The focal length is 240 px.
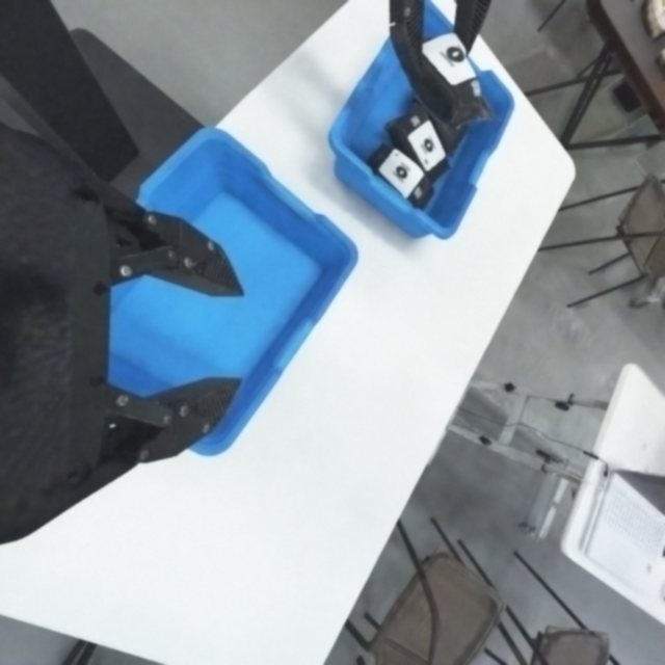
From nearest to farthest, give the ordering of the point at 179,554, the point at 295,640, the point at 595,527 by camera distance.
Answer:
the point at 179,554 < the point at 295,640 < the point at 595,527

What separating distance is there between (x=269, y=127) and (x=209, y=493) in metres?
0.548

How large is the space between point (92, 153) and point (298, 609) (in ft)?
3.516

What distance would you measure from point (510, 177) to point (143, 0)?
1621mm

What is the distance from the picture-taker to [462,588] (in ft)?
2.804

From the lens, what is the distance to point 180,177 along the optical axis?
0.278 metres

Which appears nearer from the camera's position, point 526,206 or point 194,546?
point 194,546

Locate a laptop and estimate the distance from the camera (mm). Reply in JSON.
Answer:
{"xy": [617, 532], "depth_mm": 668}

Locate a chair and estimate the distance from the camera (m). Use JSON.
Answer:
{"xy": [448, 624], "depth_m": 0.846}

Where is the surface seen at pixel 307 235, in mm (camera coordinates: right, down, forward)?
(-36, -139, 348)

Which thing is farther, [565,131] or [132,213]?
[565,131]

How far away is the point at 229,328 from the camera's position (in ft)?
1.145

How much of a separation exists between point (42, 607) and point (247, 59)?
1.780 m

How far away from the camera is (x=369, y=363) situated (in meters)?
0.416

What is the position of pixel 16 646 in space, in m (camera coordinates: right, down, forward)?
(-1.070, 1.063, 0.821)

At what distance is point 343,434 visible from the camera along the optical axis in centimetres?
39.8

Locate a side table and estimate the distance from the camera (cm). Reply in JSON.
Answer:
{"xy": [617, 40], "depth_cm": 71.0}

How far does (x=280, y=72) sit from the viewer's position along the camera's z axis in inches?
15.15

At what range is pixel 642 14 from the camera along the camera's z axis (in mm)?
734

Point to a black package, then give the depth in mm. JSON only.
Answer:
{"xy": [452, 83], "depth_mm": 258}

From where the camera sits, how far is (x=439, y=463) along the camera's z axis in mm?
1355
